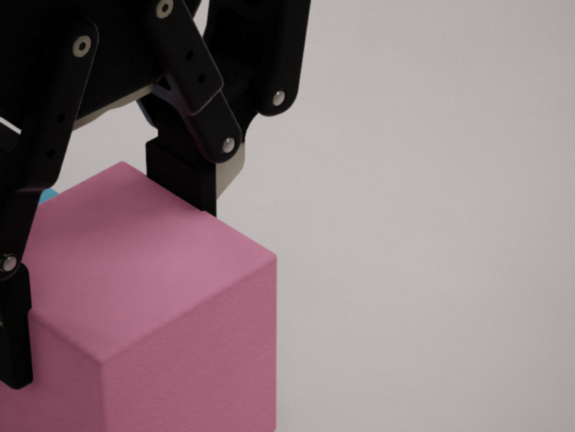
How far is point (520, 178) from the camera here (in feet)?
2.33

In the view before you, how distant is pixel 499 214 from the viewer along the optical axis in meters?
0.69

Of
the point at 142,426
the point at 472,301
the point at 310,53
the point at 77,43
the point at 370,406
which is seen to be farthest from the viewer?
the point at 310,53

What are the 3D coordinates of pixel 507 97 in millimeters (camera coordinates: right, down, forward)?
(80, -43, 750)

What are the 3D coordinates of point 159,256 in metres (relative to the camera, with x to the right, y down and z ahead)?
(-0.033, 0.010, 0.525)

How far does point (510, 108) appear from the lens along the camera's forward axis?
0.74 metres

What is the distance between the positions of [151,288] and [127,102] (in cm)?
4.7

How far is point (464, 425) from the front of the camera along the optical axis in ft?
2.00

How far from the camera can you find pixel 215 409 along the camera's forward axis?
0.54 meters

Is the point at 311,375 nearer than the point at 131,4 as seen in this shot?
No

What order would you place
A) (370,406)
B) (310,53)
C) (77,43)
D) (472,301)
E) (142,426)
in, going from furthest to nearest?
(310,53) → (472,301) → (370,406) → (142,426) → (77,43)

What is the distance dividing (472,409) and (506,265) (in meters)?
0.07

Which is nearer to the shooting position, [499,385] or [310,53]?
[499,385]

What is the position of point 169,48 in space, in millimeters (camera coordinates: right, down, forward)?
(-28, -40, 494)

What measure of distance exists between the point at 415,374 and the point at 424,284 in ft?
0.14

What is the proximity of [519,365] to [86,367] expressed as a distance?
0.589 ft

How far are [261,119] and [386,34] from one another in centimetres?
7.6

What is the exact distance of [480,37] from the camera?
78.3 cm

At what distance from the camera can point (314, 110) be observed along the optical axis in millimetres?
742

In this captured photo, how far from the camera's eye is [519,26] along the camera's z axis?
0.79 m

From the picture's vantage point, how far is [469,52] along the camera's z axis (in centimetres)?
77.4

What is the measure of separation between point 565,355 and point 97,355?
0.19m

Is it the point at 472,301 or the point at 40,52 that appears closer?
the point at 40,52
